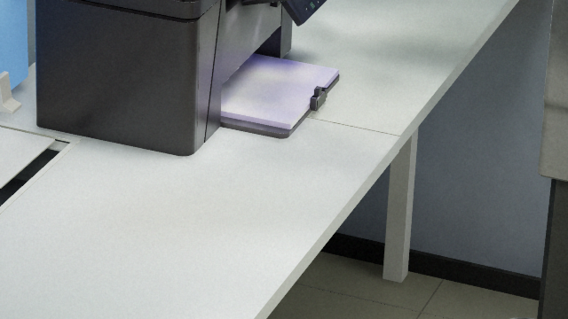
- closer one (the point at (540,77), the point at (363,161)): The point at (363,161).
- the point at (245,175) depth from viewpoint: 317 cm.
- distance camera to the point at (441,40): 362 cm.
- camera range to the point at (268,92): 338 cm.
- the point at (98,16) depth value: 316 cm.
